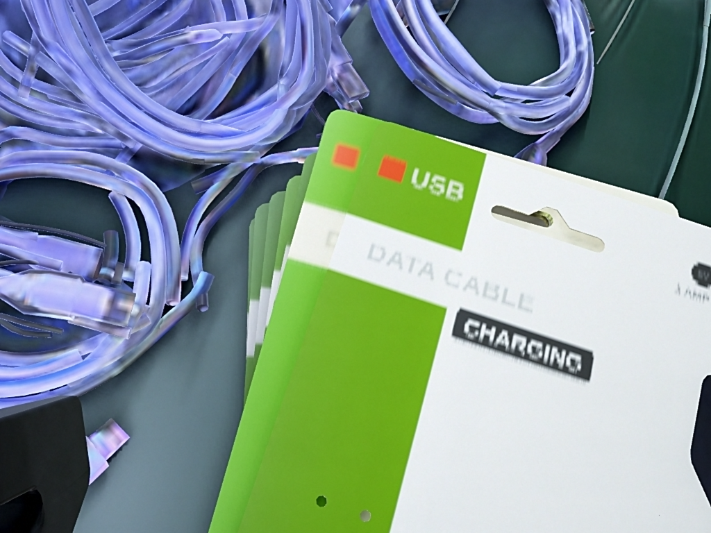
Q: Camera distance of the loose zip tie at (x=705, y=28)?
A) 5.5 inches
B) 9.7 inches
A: B
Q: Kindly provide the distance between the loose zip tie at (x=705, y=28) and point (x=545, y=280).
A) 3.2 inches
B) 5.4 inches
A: B
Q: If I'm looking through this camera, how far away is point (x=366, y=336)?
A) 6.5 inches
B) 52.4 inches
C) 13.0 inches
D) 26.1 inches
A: A
